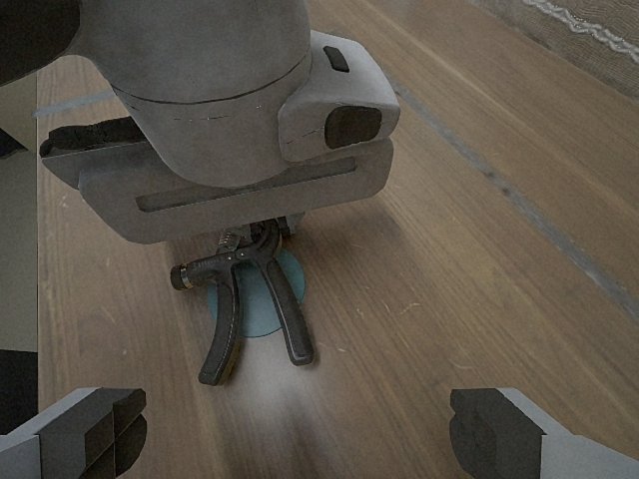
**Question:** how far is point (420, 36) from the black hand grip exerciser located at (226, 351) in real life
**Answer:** 21.5 inches

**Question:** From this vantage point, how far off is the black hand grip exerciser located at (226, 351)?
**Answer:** 7.5 inches

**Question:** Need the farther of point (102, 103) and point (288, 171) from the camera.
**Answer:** Point (102, 103)

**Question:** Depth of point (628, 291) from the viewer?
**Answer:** 9.3 inches

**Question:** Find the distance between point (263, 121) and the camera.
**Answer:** 4.2 inches

